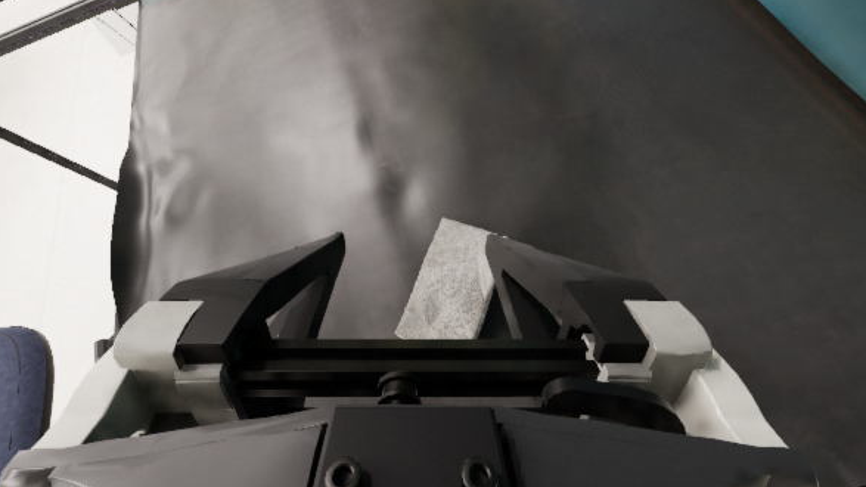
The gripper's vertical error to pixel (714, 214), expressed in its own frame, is 4.3 cm down.
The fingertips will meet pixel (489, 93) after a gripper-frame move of 7.6 cm to the right, 2.6 cm up and 24.4 cm forward.
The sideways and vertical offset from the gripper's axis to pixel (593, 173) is 16.0 cm to the right and 2.6 cm down.
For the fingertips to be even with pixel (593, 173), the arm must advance 15.1 cm.
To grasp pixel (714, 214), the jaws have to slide right.
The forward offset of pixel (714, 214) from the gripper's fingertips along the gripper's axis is 10.5 cm.
